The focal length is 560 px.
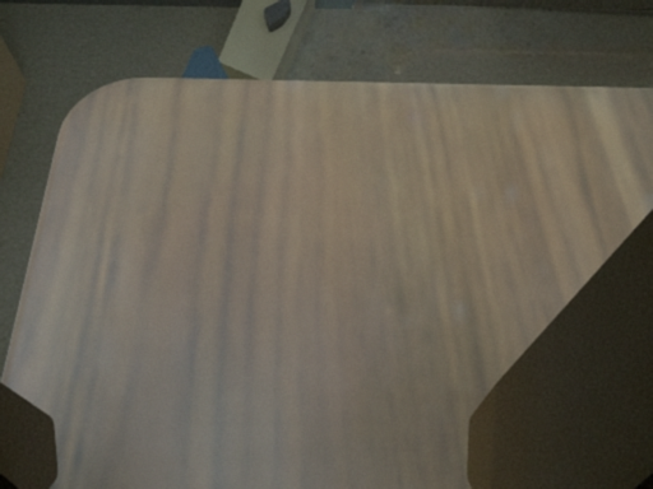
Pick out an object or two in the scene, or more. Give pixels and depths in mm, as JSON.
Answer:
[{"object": "dark grey angular block", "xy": [276, 15], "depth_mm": 1336}]

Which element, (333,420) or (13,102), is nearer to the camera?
(333,420)

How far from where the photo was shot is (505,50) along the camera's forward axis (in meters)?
1.517

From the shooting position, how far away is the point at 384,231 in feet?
0.655

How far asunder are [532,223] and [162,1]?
1.530 m

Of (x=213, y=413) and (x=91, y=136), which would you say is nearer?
(x=213, y=413)

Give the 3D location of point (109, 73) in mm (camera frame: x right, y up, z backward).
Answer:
(-538, 425, -1377)

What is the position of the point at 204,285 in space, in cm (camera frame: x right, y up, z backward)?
(-4.0, -1.4, -18.4)

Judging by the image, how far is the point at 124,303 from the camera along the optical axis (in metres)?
0.180

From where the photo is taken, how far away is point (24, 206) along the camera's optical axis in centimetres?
118.1

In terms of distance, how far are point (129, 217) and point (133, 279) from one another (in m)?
0.025

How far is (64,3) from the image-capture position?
147.8cm

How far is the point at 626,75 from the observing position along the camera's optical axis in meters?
1.503

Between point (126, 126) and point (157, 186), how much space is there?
31mm

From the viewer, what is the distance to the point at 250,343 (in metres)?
0.176

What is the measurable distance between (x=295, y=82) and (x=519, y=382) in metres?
0.183

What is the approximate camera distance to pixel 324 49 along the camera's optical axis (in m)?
1.471

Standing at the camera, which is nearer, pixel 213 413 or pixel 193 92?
pixel 213 413
